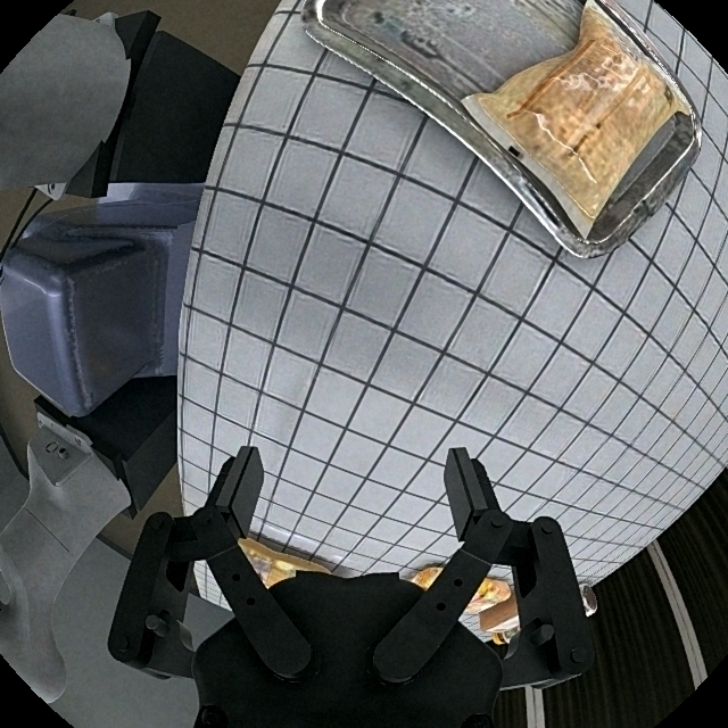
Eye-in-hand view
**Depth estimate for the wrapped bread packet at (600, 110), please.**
0.101 metres.

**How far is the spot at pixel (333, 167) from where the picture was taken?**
0.171 metres.

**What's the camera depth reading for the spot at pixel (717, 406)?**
0.201 metres.

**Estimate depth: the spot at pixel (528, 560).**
0.090 metres.

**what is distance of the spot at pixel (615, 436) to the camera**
0.234 metres.

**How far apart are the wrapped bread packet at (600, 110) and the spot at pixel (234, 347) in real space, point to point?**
0.295 metres.

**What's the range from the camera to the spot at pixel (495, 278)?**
0.191 metres.

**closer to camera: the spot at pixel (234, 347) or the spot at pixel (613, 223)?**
The spot at pixel (613, 223).

